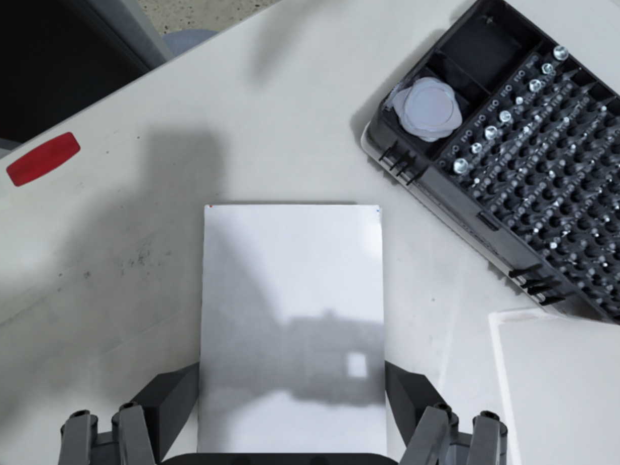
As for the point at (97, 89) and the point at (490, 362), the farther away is the point at (97, 89).
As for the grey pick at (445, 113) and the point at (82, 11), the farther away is the point at (82, 11).
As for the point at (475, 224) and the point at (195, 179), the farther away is the point at (195, 179).
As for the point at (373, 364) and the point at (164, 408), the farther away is the point at (373, 364).
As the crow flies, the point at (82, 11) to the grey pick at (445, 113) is 0.268 metres.
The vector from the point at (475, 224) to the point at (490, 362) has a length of 0.084 metres.
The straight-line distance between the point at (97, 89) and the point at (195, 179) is 0.216 metres.
